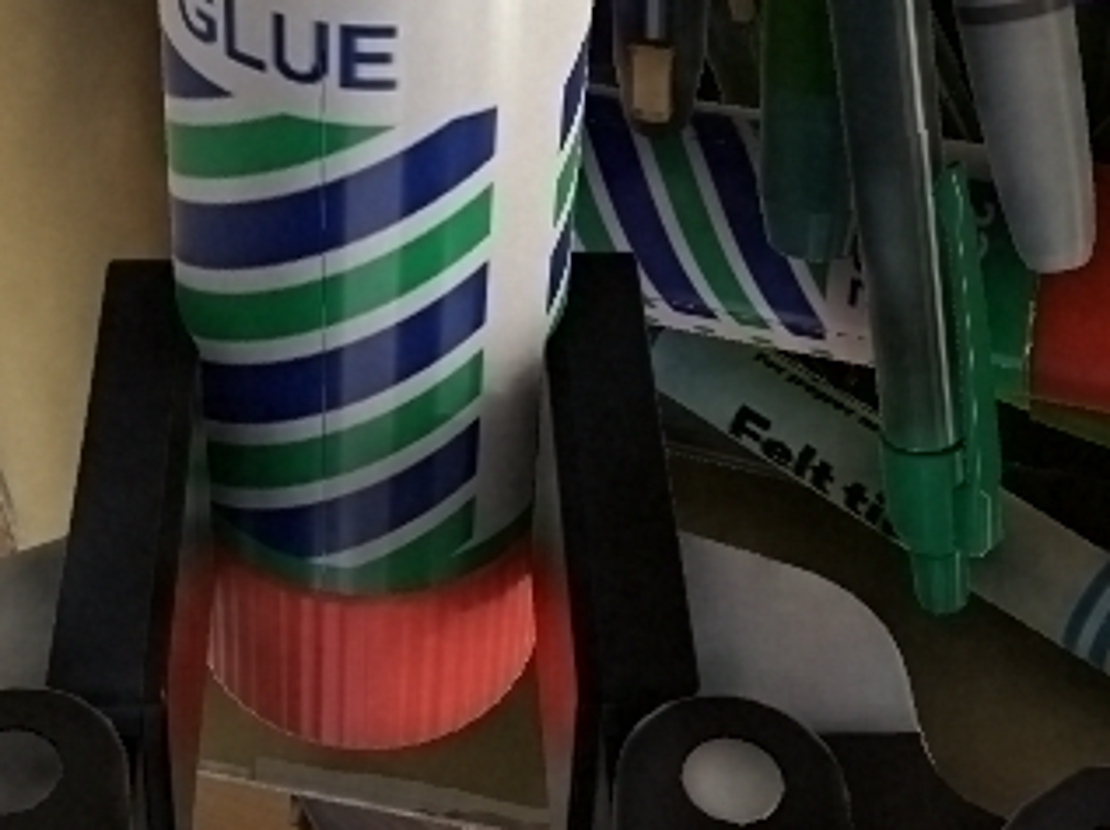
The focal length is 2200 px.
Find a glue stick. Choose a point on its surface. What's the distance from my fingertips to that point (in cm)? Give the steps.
Where the fingertips would meet: at (369, 357), depth ≈ 15.5 cm
Glue stick: at (344, 397), depth ≈ 13.5 cm
Ahead = object depth - fingertip depth = 13.5 - 15.5 = -2.0 cm
Right of the fingertips ≈ -0.2 cm
Down from the fingertips ≈ 0.0 cm
Total distance = sqrt(ahead^2 + right^2 + down^2) = sqrt((-2.0)^2 + (-0.2)^2 + 0.0^2) = 2.0 cm
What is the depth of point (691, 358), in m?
0.261
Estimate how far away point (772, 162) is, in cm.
21.8
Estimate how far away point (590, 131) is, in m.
0.243
